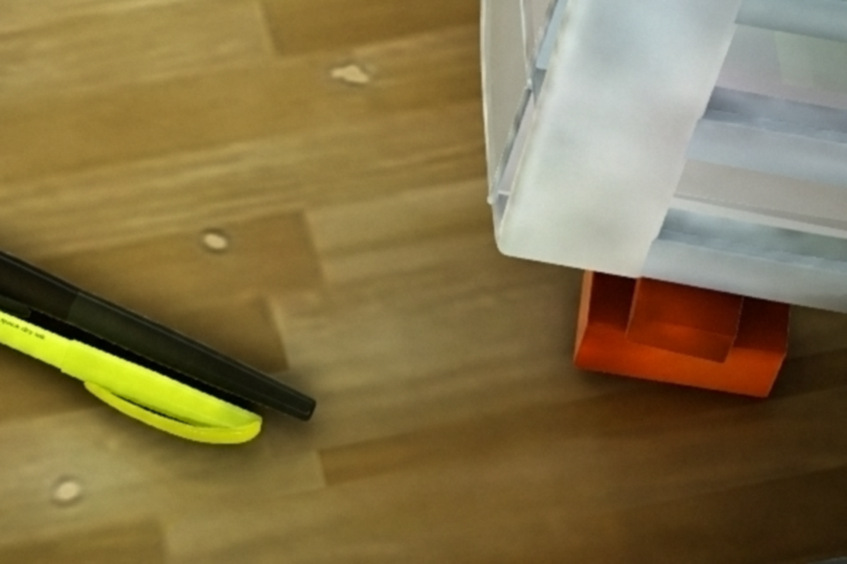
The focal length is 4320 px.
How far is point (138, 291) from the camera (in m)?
1.344
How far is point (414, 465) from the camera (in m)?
1.325
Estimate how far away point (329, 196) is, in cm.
136.4
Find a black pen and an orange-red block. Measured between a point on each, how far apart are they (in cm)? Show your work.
Black pen: pixel (26, 282), depth ≈ 132.8 cm
Orange-red block: pixel (653, 335), depth ≈ 130.4 cm
Gap in the image plane ≈ 19.2 cm
Depth gap = 132.8 - 130.4 = 2.4 cm
Distance = √(gap in the image plane² + depth gap²) = √(19.2² + 2.4²) = 19.3 cm
